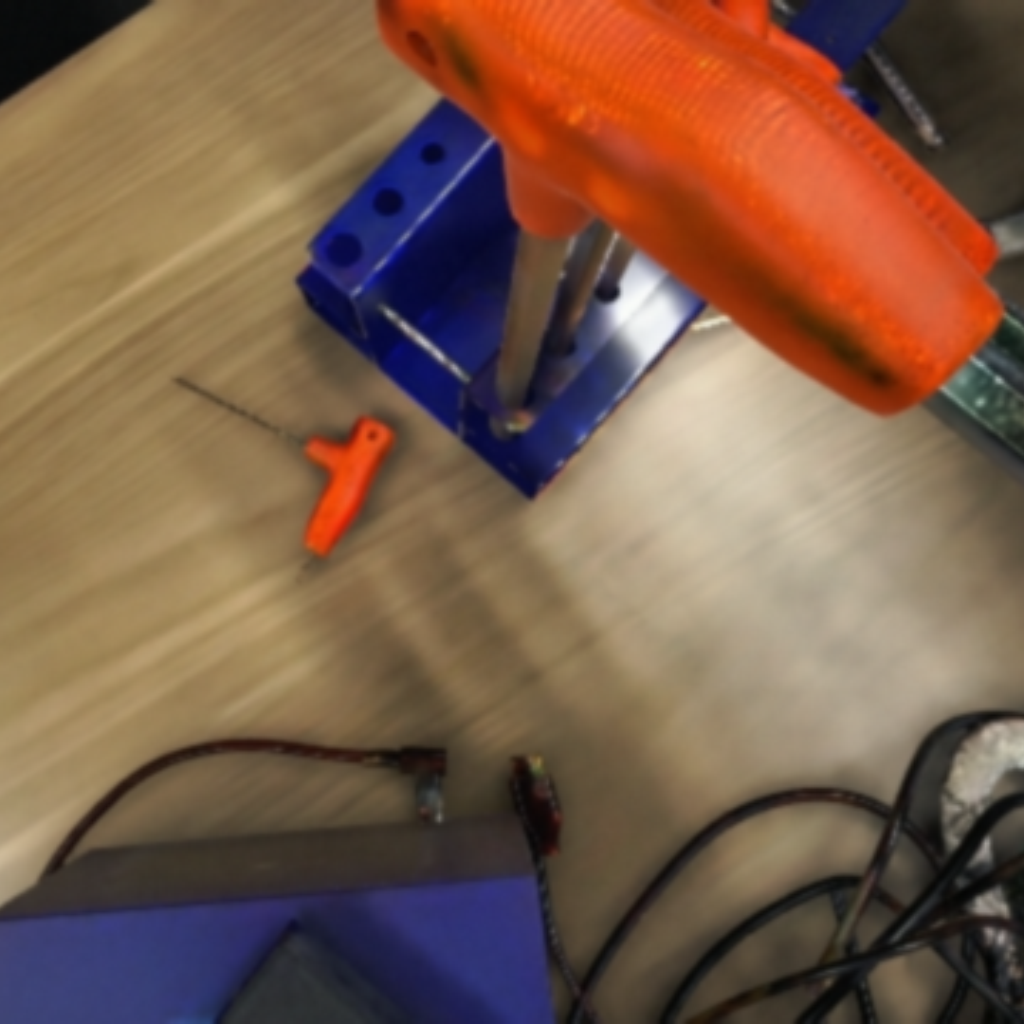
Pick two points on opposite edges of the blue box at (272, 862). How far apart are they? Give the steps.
Real span ~ 17.0 cm
Endpoints: (37, 882), (525, 841)
Span in pixels = sqrt((525 - 37)**2 + (882 - 841)**2) = 490 px
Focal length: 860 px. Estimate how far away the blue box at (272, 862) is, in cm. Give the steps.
Distance = focal length * real span / span in pixels = 860 * 17.0 / 490 = 29.8 cm
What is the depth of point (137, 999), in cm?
25.5
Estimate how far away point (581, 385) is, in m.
0.314
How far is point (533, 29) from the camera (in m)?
0.108
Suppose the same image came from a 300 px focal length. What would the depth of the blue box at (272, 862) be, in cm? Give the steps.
Distance = focal length * real span / span in pixels = 300 * 17.0 / 490 = 10.4 cm
